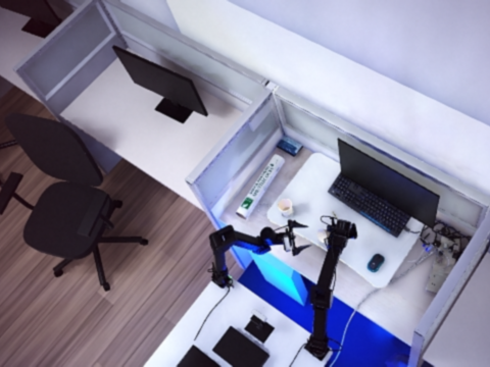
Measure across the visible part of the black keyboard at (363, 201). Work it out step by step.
Actual size ≈ 42.9 cm
Opposite edges: (333, 182), (404, 227)
Size in pixels = √((404 - 333)² + (227 - 182)²) = 84 px
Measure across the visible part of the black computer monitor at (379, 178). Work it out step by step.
Actual size ≈ 53.4 cm
Opposite edges: (339, 154), (436, 213)
Size in pixels = √((436 - 339)² + (213 - 154)²) = 114 px
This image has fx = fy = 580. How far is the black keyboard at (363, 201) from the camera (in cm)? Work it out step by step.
Depth = focal length × actual size / size in pixels = 580 × 42.9 / 84 = 296.2 cm
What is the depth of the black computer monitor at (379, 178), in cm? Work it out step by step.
Depth = focal length × actual size / size in pixels = 580 × 53.4 / 114 = 271.7 cm
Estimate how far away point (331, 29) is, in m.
2.198
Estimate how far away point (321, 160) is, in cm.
306.8
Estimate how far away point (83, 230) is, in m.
3.175
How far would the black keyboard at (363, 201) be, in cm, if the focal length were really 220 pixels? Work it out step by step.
Depth = focal length × actual size / size in pixels = 220 × 42.9 / 84 = 112.4 cm
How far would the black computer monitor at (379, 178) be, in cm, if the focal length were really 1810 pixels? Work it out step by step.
Depth = focal length × actual size / size in pixels = 1810 × 53.4 / 114 = 847.8 cm
